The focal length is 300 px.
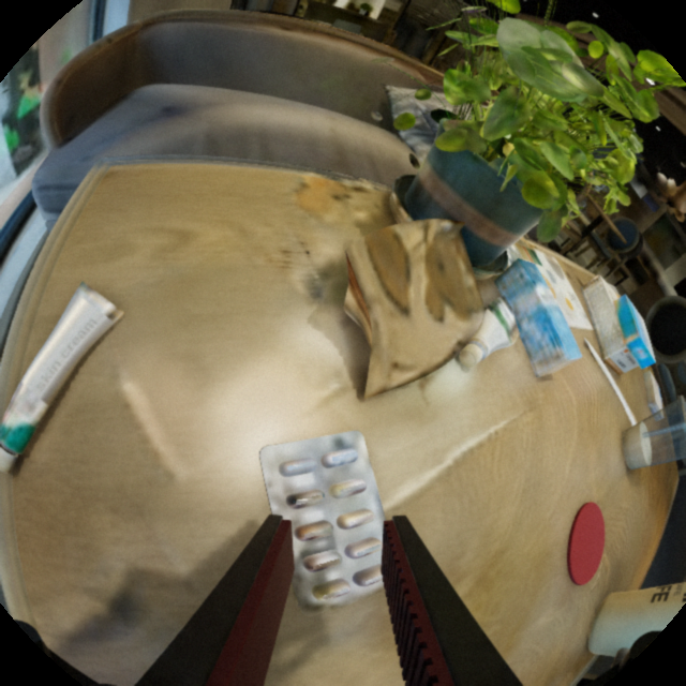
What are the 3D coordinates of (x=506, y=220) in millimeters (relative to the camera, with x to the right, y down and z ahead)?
(141, -106, 214)

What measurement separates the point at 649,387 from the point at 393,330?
693mm

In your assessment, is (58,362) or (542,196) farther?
(542,196)

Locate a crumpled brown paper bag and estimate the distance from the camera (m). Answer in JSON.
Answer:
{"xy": [428, 297], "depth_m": 0.206}

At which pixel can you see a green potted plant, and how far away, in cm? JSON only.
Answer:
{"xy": [463, 162], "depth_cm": 19.6}

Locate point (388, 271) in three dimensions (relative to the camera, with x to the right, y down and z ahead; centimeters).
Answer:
(2.8, -4.3, 17.4)

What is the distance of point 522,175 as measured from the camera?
0.473ft

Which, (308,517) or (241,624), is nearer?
(241,624)

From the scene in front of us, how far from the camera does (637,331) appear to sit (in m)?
0.272

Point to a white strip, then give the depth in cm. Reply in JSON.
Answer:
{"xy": [607, 373], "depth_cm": 31.7}

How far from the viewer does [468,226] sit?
0.765 ft

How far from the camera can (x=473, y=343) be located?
208 mm

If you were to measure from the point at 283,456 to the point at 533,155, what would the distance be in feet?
0.723

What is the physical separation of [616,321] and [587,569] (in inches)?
14.29

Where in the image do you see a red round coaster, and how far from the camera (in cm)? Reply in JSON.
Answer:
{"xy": [583, 538], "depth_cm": 17.1}

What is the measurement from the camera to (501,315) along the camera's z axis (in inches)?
9.79

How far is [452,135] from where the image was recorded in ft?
0.489

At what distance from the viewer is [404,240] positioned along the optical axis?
190 mm

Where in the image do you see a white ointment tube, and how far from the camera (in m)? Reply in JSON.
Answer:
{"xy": [75, 333], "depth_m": 0.115}

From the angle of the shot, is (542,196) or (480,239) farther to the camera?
(480,239)

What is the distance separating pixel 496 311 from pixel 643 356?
0.310 metres

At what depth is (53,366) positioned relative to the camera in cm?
10.1
